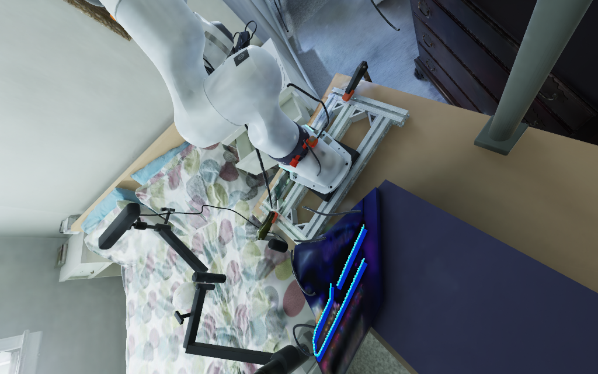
> Which has the larger depth value, the surface at 425,340 or the surface at 219,349?
the surface at 219,349
> Please determine whether the surface at 566,11 is closer to the camera than the surface at 100,134. (yes/no)
yes
> Along the viewing direction, how far away is the surface at 368,345?
around 1.201m
> Distance from the surface at 368,345 to the surface at 566,11?
around 1.410m
> Tell me which of the surface at 55,67 and the surface at 300,151 sits nearer to the lens.
the surface at 300,151
> For the log: distance between the surface at 100,134 and the surface at 219,349?
around 1.450m
> From the surface at 55,67, how far is the surface at 425,340?
around 1.628m
